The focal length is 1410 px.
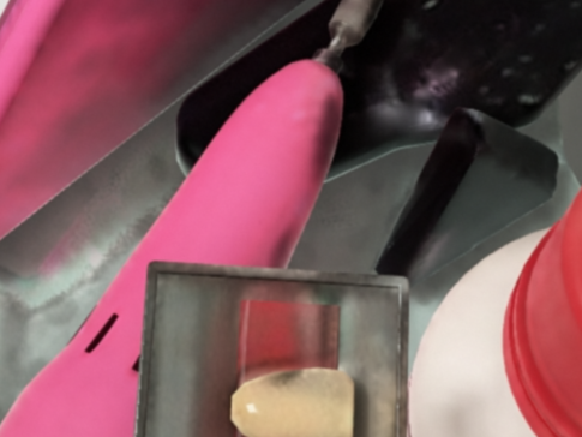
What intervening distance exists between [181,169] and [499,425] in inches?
3.95

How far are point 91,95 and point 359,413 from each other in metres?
0.11

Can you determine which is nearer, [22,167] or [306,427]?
[306,427]

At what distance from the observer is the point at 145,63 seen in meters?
0.22

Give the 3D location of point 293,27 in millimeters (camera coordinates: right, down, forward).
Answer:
(0, -32, 236)

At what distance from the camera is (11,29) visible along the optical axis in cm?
20.0

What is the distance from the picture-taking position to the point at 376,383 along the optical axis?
4.65 inches

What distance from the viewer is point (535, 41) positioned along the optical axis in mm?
235

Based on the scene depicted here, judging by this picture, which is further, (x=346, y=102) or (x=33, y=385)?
(x=346, y=102)

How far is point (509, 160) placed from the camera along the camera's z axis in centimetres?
21.2

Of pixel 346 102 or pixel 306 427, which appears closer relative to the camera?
pixel 306 427

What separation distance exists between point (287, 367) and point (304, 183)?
0.09 meters

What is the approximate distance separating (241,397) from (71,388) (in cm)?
7.9

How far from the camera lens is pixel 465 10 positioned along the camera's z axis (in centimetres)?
23.8

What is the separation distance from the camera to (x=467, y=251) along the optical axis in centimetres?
22.9

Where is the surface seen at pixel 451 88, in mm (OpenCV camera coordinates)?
(26, -21, 231)

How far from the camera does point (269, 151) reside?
8.10 inches

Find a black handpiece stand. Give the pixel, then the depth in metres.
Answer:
(438, 46), 0.234 metres
